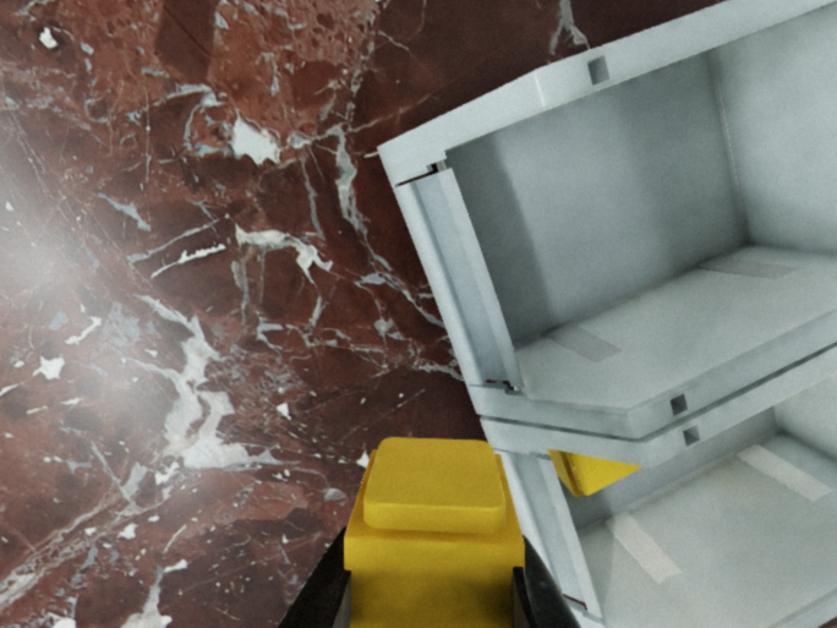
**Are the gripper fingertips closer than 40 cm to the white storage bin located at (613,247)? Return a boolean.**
true

